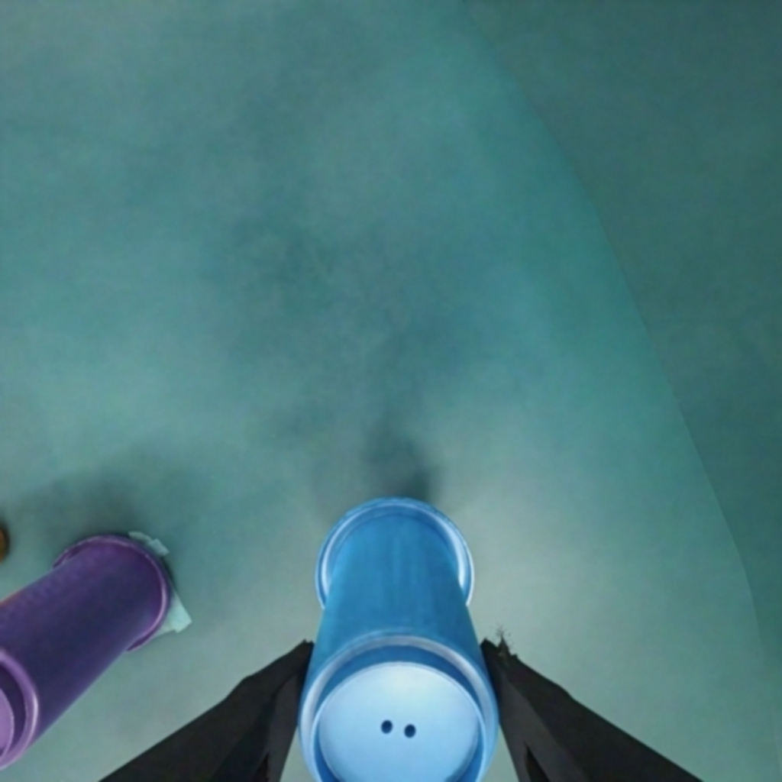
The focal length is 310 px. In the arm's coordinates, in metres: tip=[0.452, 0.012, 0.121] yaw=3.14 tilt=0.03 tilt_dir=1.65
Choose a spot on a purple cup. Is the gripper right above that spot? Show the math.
Purple cup: at (64, 627)
Where the gripper would land: (393, 526)
Error right in the image ~ -0.153 m
Error up in the image ~ -0.021 m
Image right, in the arm's axes = (cos(yaw), sin(yaw)) = (cos(3.14), sin(3.14)) = (-1.000, 0.002)
Image up, in the arm's axes = (-sin(yaw), cos(yaw)) = (-0.002, -1.000)
Move = error right * image right + error up * image up = -0.153 * (-1.000, 0.002) + (-0.021) * (-0.002, -1.000) = (0.153, 0.021) m
New position = tip + move = (0.452, 0.012) + (0.153, 0.021) = (0.605, 0.033) m
Distance to move = sqrt(0.153**2 + 0.021**2) = 0.154 m
Lined up (within 0.02 m)? 0.154 >= 0.02, so no
